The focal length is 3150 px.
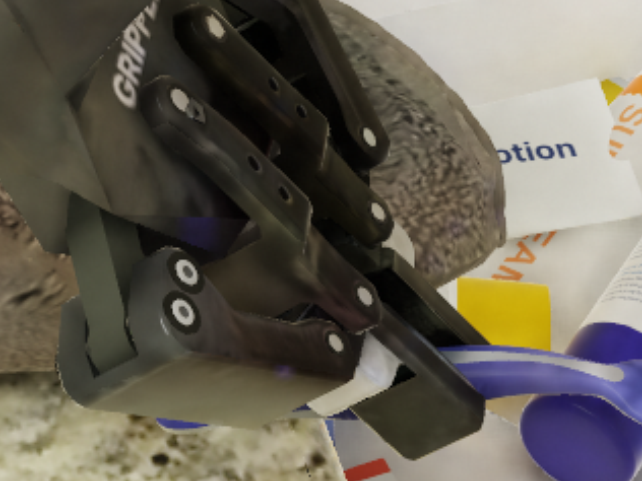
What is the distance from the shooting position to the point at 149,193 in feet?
1.944

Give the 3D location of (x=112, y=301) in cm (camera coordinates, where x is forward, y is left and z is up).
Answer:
(58.2, 3.8, -1.1)

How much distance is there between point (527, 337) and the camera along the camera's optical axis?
3.043 ft

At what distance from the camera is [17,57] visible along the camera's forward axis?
1.872ft

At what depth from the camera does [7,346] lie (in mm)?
759

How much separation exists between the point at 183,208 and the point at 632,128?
407 mm

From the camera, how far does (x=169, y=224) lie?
0.597 metres

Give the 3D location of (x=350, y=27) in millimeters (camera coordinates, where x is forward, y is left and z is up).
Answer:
(811, -8, 55)

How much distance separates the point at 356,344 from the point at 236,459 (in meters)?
0.148

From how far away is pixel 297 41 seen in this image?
2.155 ft

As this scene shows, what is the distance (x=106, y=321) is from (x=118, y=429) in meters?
0.203

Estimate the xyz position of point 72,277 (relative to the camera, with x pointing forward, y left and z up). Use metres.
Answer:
(0.743, 0.058, -0.009)

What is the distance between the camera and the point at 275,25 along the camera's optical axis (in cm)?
65.8

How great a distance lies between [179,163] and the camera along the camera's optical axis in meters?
0.602

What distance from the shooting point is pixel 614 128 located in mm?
989
